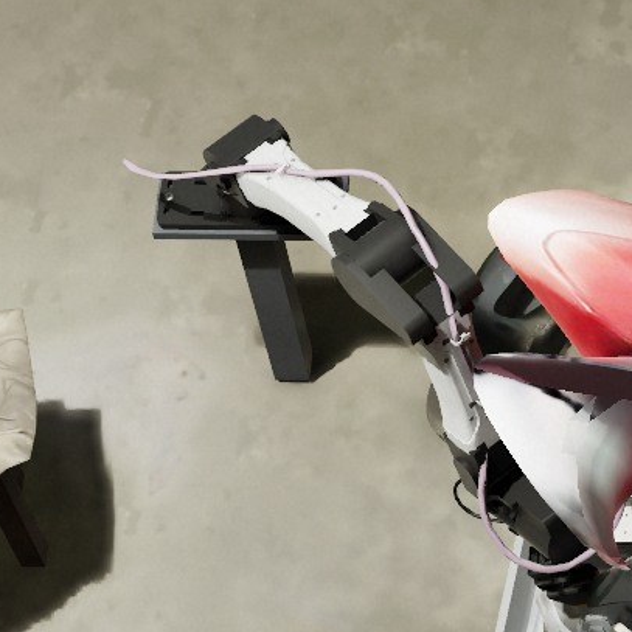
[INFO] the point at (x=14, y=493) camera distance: 2.9 metres
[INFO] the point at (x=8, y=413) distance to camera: 2.8 metres
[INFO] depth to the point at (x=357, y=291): 2.5 metres
